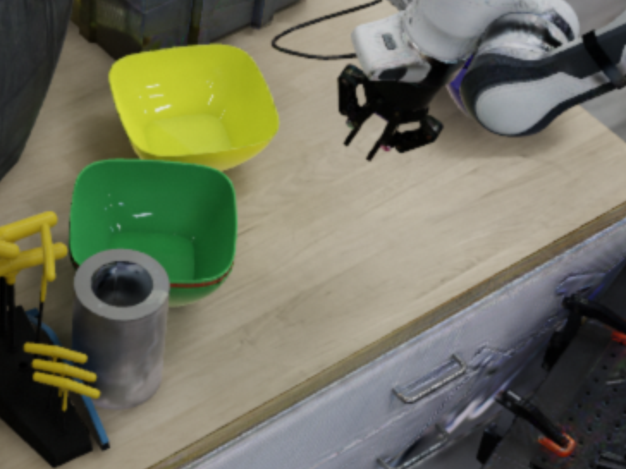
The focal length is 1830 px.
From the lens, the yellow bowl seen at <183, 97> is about 2.41 meters away.
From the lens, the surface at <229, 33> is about 2.53 meters away.
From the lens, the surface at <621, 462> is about 2.21 meters away.
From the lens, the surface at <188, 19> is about 2.44 meters away.
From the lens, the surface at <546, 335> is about 2.50 meters away.
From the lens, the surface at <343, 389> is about 2.20 meters away.
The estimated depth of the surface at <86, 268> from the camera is 2.00 meters.
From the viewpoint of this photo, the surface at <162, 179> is 2.23 meters away.
